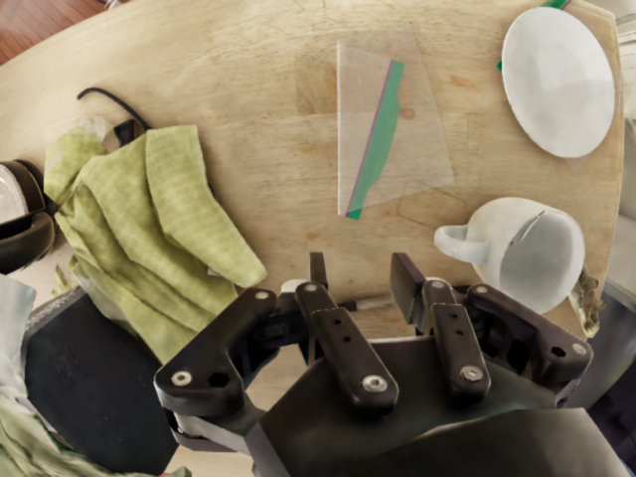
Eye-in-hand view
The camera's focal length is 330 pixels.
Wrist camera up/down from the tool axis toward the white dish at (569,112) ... up
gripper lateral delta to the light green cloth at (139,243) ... left by 187 millimetres
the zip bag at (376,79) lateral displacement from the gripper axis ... right by 44 millimetres
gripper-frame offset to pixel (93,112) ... left by 274 millimetres, up by 105 millimetres, forward by 197 millimetres
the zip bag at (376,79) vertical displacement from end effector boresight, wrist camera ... up by 116 millimetres
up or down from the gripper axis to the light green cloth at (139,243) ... down
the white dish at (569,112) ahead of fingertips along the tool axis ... 139 millimetres
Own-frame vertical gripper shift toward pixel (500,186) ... up
